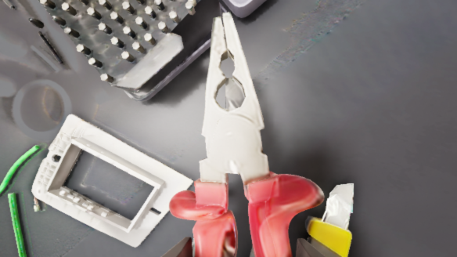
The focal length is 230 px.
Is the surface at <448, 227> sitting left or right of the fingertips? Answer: right
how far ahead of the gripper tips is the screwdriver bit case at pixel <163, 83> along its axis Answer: 8.2 cm
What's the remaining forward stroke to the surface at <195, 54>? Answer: 8.7 cm
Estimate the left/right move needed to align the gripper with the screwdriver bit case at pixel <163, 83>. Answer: 5.8 cm left
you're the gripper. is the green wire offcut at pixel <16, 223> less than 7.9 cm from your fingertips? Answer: no
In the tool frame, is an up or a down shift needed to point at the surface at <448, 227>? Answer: down
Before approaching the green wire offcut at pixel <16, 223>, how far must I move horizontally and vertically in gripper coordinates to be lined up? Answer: 17.3 cm left, 3.3 cm down
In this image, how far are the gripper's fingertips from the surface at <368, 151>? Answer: 12.4 cm
